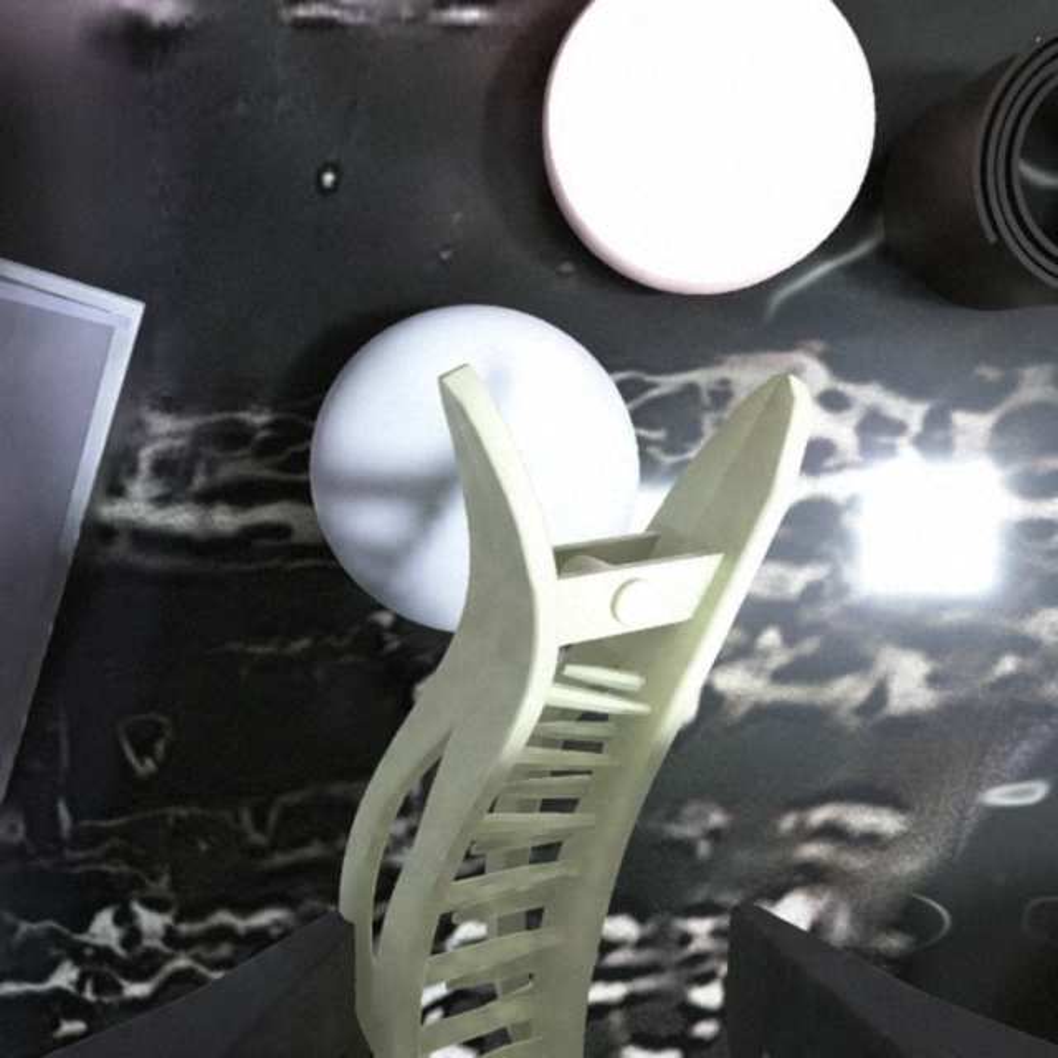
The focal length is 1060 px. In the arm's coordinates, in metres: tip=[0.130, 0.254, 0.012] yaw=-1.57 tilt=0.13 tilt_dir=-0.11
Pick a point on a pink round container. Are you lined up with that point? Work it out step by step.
Pink round container: pixel (665, 141)
Spot straight below the gripper: (532, 722)
Gap right in the picture ≈ 0.020 m
Gap up in the picture ≈ 0.098 m
Picture right, in the arm's axes = (cos(yaw), sin(yaw)) = (cos(-1.57), sin(-1.57)) = (0.001, -1.000)
Picture up, in the arm's axes = (-sin(yaw), cos(yaw)) = (1.000, 0.001)
Move = gap right * picture right + gap up * picture up = 0.020 * (0.001, -1.000) + 0.098 * (1.000, 0.001) = (0.098, -0.020) m
Target = tip + move = (0.130, 0.254) + (0.098, -0.020) = (0.228, 0.234) m
Distance to move = sqrt(0.098^2 + (-0.020)^2) = 0.100 m
Lined up (within 0.02 m)? 0.100 >= 0.02, so no
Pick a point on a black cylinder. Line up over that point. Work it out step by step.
Black cylinder: pixel (1010, 263)
Spot straight below the gripper: (532, 722)
Gap right in the picture ≈ 0.069 m
Gap up in the picture ≈ 0.078 m
Picture right, in the arm's axes = (cos(yaw), sin(yaw)) = (cos(-1.57), sin(-1.57)) = (0.001, -1.000)
Picture up, in the arm's axes = (-sin(yaw), cos(yaw)) = (1.000, 0.001)
Move = gap right * picture right + gap up * picture up = 0.069 * (0.001, -1.000) + 0.078 * (1.000, 0.001) = (0.078, -0.069) m
Target = tip + move = (0.130, 0.254) + (0.078, -0.069) = (0.208, 0.185) m
Distance to move = sqrt(0.078^2 + (-0.069)^2) = 0.104 m
Lined up to begin with (within 0.02 m)? 0.104 >= 0.02, so no
